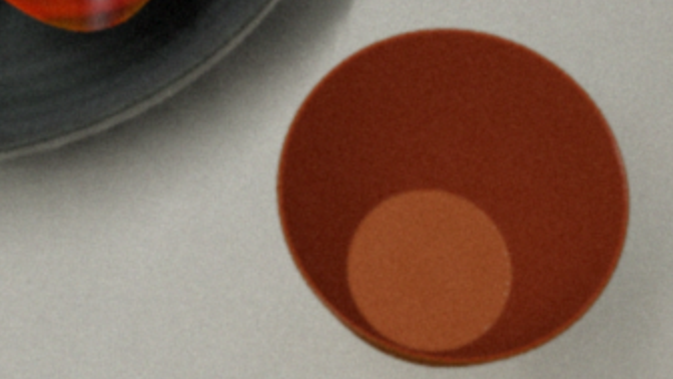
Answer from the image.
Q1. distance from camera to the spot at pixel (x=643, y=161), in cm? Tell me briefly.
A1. 30.9 centimetres, roughly.

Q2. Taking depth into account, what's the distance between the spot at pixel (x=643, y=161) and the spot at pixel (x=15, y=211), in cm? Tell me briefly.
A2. About 19.3 centimetres apart.

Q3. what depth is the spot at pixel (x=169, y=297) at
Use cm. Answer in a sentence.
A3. The spot at pixel (x=169, y=297) sits about 29.9 centimetres away.

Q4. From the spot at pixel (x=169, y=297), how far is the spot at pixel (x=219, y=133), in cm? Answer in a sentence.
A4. They're about 5.3 centimetres apart.

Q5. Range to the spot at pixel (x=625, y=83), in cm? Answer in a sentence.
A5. I'd estimate 31.8 centimetres.

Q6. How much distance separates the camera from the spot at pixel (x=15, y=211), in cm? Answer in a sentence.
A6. Its depth is about 30.8 centimetres.

